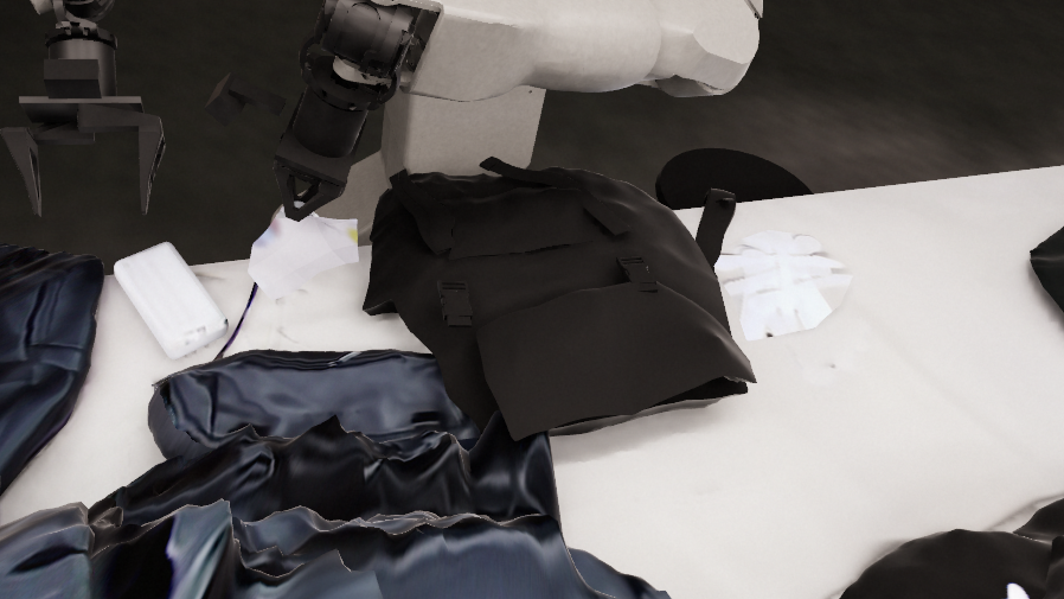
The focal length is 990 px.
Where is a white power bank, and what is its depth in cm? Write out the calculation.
Location: (170, 299)
Opposite edges: (142, 317), (198, 280)
Size in pixels = √((198 − 142)² + (317 − 280)²) = 67 px
Physical size ≈ 7.5 cm
Depth = focal length × physical size ÷ size in pixels = 990 × 7.5 ÷ 67 = 110.8 cm
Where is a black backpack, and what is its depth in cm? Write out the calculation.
Location: (524, 282)
Opposite edges: (368, 314), (716, 274)
Size in pixels = √((716 − 368)² + (314 − 274)²) = 350 px
Physical size ≈ 42.8 cm
Depth = focal length × physical size ÷ size in pixels = 990 × 42.8 ÷ 350 = 121.1 cm
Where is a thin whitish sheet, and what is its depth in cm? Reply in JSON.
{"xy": [281, 243], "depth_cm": 99.4}
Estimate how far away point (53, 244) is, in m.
2.19
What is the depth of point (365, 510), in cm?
87.3
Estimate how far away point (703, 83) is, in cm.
106.1
